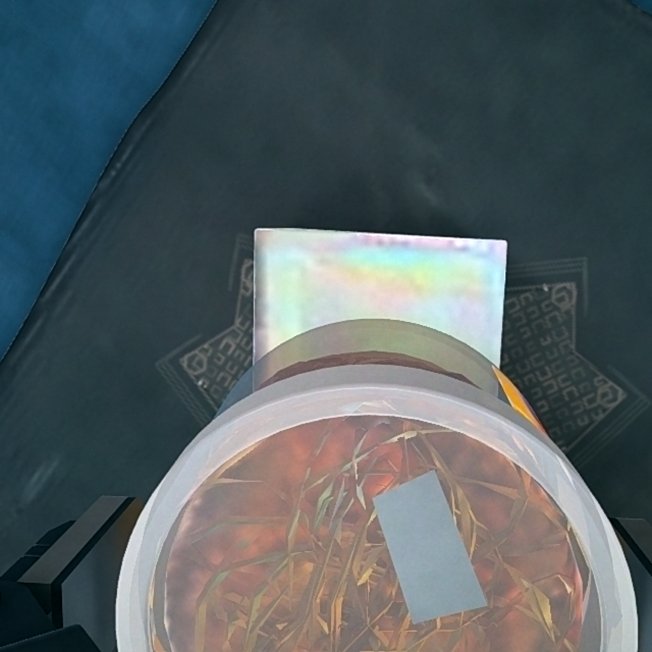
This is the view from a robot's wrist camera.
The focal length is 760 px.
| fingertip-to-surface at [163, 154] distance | 0.142 m |
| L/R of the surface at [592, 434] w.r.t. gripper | right |
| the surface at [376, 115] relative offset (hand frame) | right: 0.001 m, up: 0.093 m, forward: 0.096 m |
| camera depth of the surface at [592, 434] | 0.240 m |
